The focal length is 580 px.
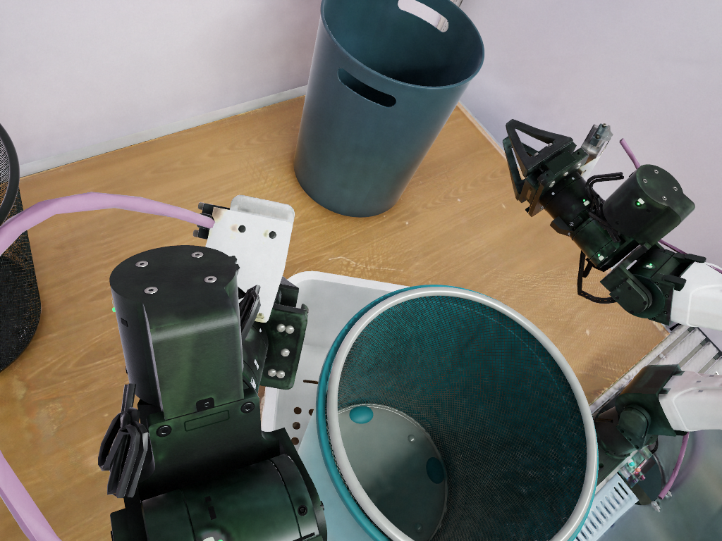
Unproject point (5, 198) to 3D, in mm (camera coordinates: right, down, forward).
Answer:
(-304, -62, 495)

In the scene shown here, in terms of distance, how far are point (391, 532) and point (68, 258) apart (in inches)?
22.76

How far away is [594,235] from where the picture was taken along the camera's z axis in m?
0.668

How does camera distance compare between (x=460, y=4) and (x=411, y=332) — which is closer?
(x=411, y=332)

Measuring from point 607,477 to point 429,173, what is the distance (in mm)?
557

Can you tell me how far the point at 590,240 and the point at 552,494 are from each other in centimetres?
30.0

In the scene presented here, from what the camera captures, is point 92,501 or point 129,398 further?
point 92,501

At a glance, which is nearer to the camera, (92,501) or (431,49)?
(92,501)

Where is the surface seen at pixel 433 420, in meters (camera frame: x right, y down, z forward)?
(0.090, 0.186, 0.717)

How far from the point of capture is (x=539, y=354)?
1.791 ft

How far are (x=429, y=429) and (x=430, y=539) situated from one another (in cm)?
12.6

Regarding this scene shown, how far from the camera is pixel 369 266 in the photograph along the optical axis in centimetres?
88.6

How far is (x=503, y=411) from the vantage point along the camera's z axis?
0.610 metres

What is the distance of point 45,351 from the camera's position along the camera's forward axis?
694 mm

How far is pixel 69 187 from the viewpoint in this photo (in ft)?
2.680

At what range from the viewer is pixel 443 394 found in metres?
0.676

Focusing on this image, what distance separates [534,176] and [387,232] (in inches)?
11.62

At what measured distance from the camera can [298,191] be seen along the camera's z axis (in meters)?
0.924

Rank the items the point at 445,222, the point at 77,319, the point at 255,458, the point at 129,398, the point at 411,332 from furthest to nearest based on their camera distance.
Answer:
the point at 445,222
the point at 77,319
the point at 411,332
the point at 255,458
the point at 129,398

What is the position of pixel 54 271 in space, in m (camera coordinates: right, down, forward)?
(-0.397, 0.001, 0.748)

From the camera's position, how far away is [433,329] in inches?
23.22

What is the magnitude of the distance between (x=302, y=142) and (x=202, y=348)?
0.670 metres

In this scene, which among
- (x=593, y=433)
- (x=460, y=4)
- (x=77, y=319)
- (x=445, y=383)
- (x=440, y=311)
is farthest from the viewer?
(x=460, y=4)
